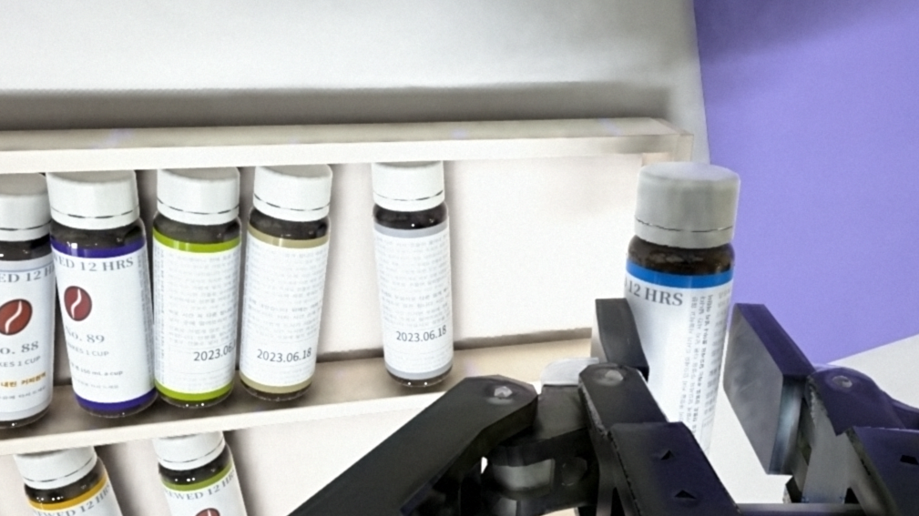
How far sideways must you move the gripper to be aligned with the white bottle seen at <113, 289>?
15.2 centimeters to the left
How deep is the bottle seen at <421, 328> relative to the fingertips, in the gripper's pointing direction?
7.1 centimeters
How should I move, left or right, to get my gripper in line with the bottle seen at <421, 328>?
left
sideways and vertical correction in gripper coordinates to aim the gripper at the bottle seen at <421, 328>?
6.8 centimeters to the left and 2.7 centimeters down
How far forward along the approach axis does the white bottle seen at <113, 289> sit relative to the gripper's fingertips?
5.2 centimeters
